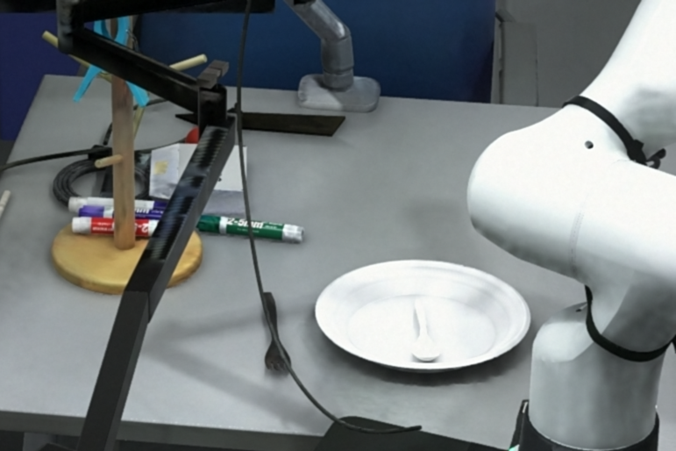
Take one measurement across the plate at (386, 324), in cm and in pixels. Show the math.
True size ~ 22.8 cm
Edges: (315, 316), (530, 316)
Apparent size = 530 - 315 = 215 px
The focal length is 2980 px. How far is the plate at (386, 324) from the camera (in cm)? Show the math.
Depth = focal length * true size / apparent size = 2980 * 22.8 / 215 = 316.0 cm
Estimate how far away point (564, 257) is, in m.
2.472
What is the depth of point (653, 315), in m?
2.450
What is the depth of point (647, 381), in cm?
252.8
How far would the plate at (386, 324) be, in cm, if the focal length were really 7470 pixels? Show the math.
Depth = focal length * true size / apparent size = 7470 * 22.8 / 215 = 792.2 cm
